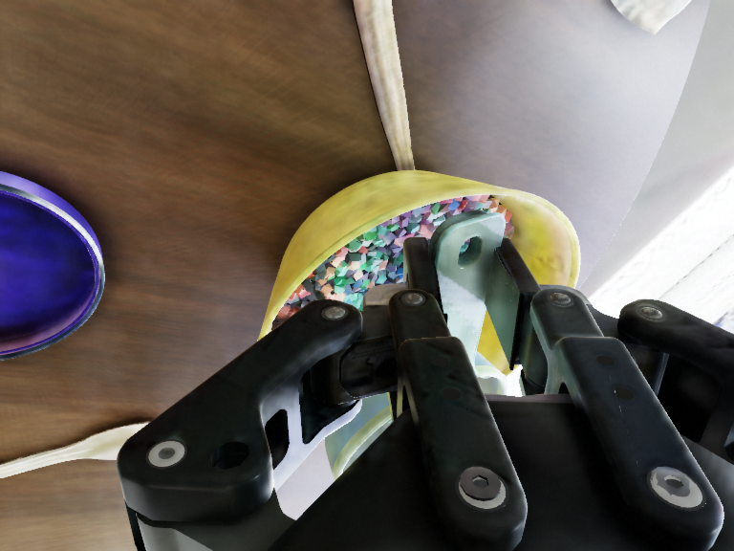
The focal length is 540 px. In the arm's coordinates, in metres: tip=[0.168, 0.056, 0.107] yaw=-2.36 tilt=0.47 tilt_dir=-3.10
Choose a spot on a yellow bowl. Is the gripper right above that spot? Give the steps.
Yellow bowl: at (321, 238)
Where the gripper would land: (339, 105)
Gap right in the picture ≈ -0.026 m
Gap up in the picture ≈ -0.032 m
Picture right, in the arm's axes = (cos(yaw), sin(yaw)) = (cos(-2.36), sin(-2.36)) = (-0.710, -0.704)
Picture up, in the arm's axes = (-sin(yaw), cos(yaw)) = (0.704, -0.710)
Move = gap right × picture right + gap up × picture up = -0.026 × (-0.710, -0.704) + (-0.032) × (0.704, -0.710) = (-0.004, 0.041) m
Target = tip + move = (0.168, 0.056) + (-0.004, 0.041) = (0.164, 0.097) m
Length of the move = √((-0.004)² + 0.041²) = 0.041 m
Lined up (within 0.02 m)? 0.041 ≥ 0.02, so no
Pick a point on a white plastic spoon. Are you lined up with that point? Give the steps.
White plastic spoon: at (95, 447)
Where the gripper would land: (339, 105)
Gap right in the picture ≈ -0.171 m
Gap up in the picture ≈ -0.201 m
Picture right, in the arm's axes = (cos(yaw), sin(yaw)) = (cos(-2.36), sin(-2.36)) = (-0.710, -0.704)
Picture up, in the arm's axes = (-sin(yaw), cos(yaw)) = (0.704, -0.710)
Move = gap right × picture right + gap up × picture up = -0.171 × (-0.710, -0.704) + (-0.201) × (0.704, -0.710) = (-0.020, 0.263) m
Target = tip + move = (0.168, 0.056) + (-0.020, 0.263) = (0.148, 0.319) m
Length of the move = √((-0.020)² + 0.263²) = 0.264 m
Lined up (within 0.02 m)? 0.264 ≥ 0.02, so no
